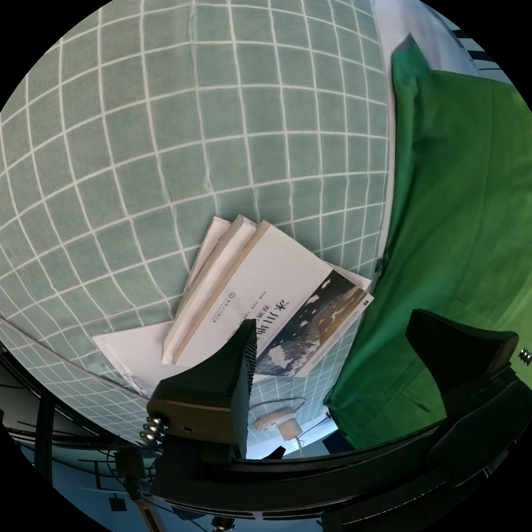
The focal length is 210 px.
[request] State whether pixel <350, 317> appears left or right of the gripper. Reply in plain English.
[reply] Right, as far as I can tell.
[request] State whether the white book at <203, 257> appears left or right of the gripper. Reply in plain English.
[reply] Left, as far as I can tell.
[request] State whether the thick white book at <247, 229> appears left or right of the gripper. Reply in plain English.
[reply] Left, as far as I can tell.
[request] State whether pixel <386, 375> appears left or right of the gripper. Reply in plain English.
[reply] Right, as far as I can tell.
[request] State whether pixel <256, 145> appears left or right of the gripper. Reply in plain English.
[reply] Left, as far as I can tell.
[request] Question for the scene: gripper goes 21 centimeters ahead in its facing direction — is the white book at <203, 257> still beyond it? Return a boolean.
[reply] false
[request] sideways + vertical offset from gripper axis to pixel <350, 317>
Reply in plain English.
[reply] The sideways and vertical offset from the gripper's axis to pixel <350, 317> is 8.7 centimeters to the right and 9.7 centimeters down.
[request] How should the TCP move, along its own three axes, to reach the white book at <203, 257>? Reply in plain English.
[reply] The gripper should go 10.4 centimeters to the left, 1.9 centimeters up and 9.1 centimeters forward.
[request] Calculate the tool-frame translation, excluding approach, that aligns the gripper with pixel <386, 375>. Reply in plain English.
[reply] The in-plane displacement from the gripper axis to pixel <386, 375> amounts to 23.7 centimeters to the right and 29.0 centimeters down.
